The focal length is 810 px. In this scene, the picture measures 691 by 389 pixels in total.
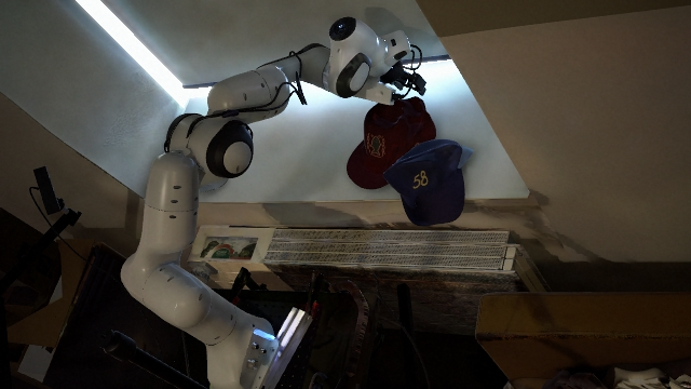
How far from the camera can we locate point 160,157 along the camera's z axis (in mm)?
1643

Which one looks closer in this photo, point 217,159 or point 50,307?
point 217,159

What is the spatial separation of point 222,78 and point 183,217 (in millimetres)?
962

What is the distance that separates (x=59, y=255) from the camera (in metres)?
2.654

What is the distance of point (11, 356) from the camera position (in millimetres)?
3061

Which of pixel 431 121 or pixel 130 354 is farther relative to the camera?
pixel 431 121

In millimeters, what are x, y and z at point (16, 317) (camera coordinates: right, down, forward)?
(-1258, 469, 3084)

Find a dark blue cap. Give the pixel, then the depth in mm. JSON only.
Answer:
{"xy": [417, 175], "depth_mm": 1938}

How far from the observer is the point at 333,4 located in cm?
200.8

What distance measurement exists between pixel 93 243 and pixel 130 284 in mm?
912

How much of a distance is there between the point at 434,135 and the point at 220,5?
2.220ft

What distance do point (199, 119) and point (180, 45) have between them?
858 mm

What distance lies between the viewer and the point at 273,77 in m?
1.735

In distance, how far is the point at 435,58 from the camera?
7.015 feet

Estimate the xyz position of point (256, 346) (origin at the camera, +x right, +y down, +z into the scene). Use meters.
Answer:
(-0.208, 0.355, 1.886)

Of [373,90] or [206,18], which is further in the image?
[206,18]

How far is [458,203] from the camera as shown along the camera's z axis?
1918mm

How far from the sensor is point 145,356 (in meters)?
1.330
